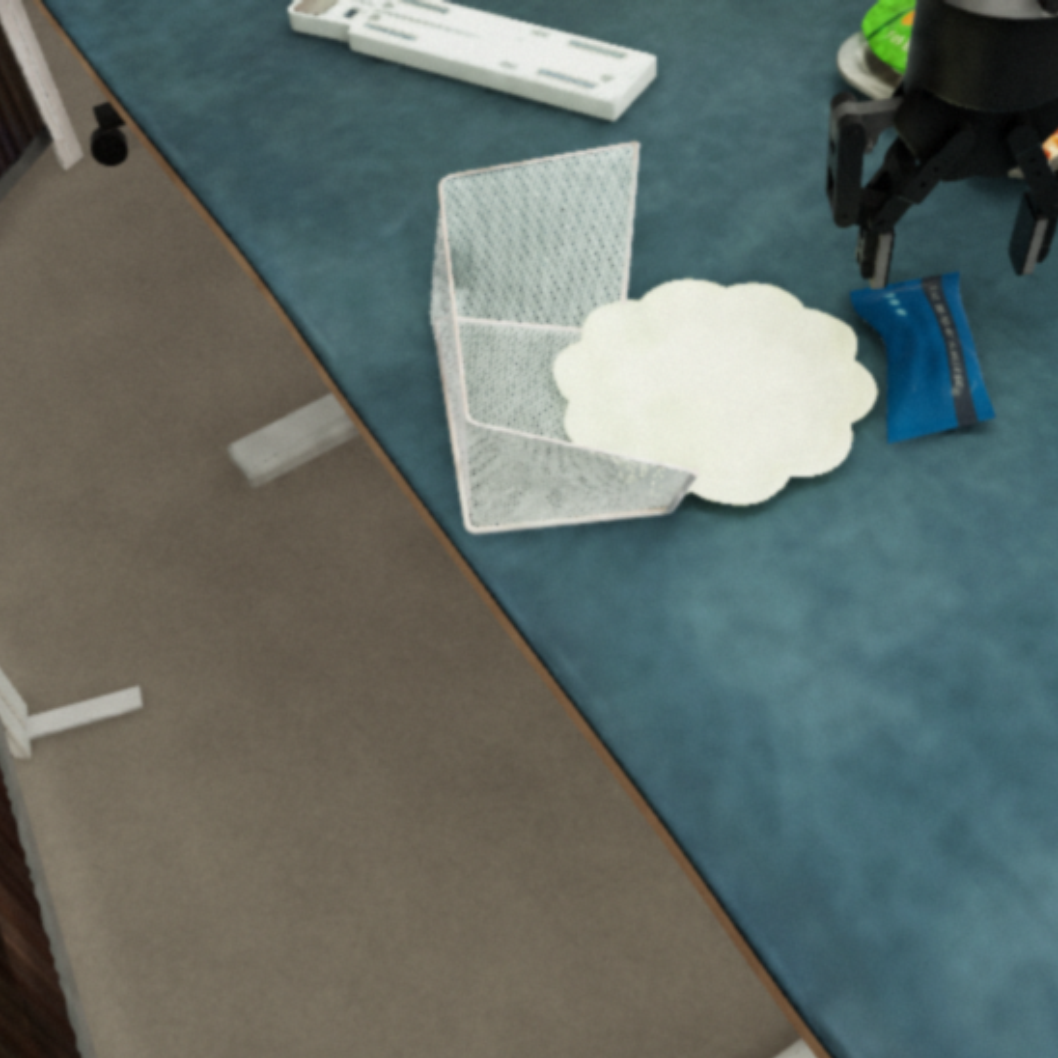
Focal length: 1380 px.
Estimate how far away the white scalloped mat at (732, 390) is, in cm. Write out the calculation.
Real size ≈ 16.9 cm
Opposite edges: (585, 323), (851, 445)
Size in pixels = sqrt((851 - 585)^2 + (445 - 323)^2) = 293 px
Distance from the camera = focal length * real size / size in pixels = 1380 * 16.9 / 293 = 79.6 cm
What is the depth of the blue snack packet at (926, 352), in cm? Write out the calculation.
Real size ≈ 4.8 cm
Opposite edges: (886, 363), (973, 341)
Size in pixels = sqrt((973 - 886)^2 + (363 - 341)^2) = 90 px
Distance from the camera = focal length * real size / size in pixels = 1380 * 4.8 / 90 = 73.6 cm
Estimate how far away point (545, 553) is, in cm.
70.8
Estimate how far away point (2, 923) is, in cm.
114.7
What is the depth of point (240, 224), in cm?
88.6
